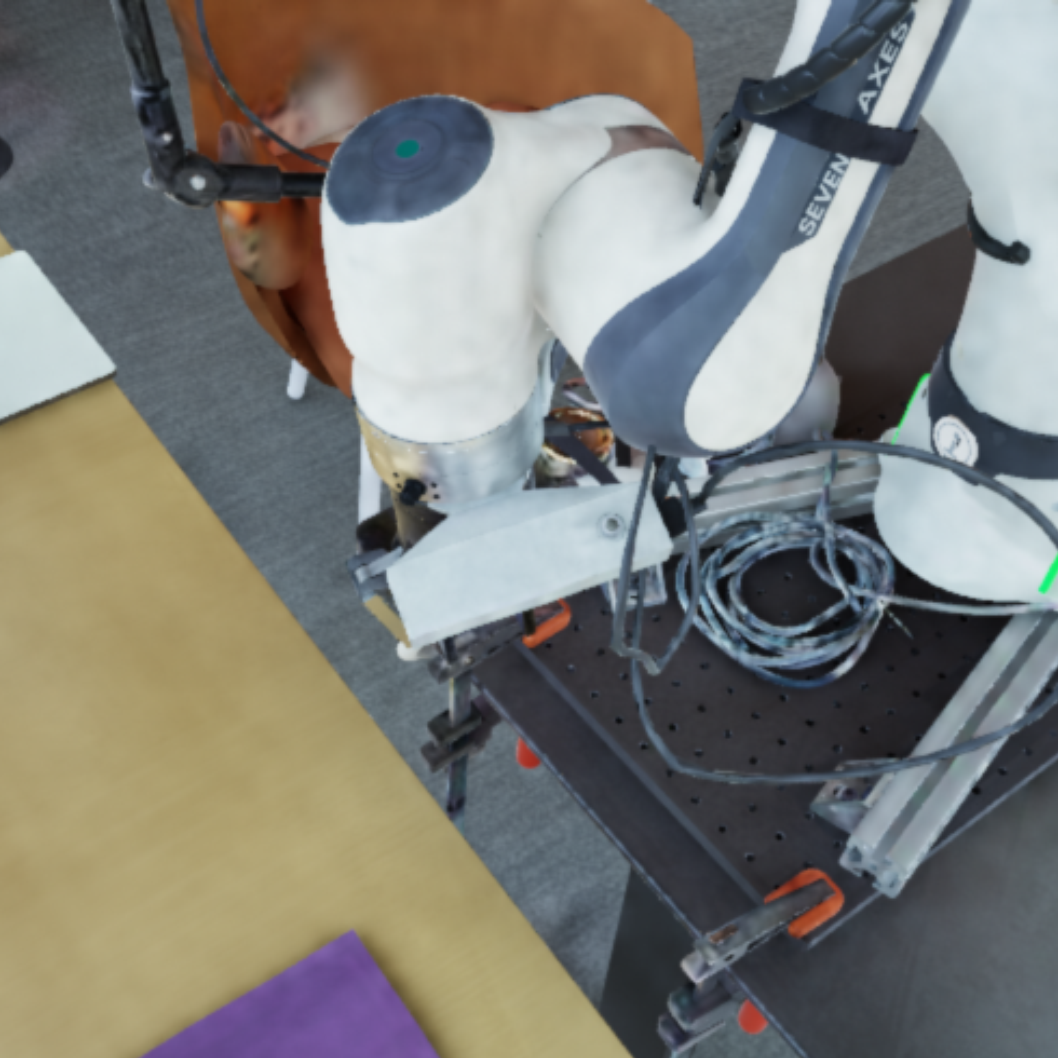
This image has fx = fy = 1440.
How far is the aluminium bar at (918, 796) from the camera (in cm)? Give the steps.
Actual span ~ 4.0 cm
Opposite edges: (893, 779), (950, 819)
Span in the image = sqrt((950 - 893)**2 + (819 - 779)**2) = 70 px
Distance = focal length * actual span / span in the image = 1440 * 4.0 / 70 = 82.3 cm
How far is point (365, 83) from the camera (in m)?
2.010
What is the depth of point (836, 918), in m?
0.869
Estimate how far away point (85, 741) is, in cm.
106.2
